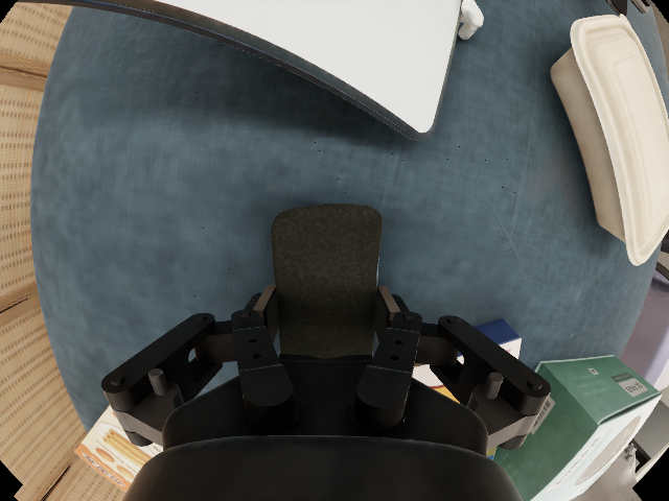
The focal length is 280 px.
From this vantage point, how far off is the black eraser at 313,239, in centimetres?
It's about 13.6 centimeters away.
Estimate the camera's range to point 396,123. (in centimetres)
Looks like 10.7 centimeters.
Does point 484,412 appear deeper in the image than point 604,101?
no
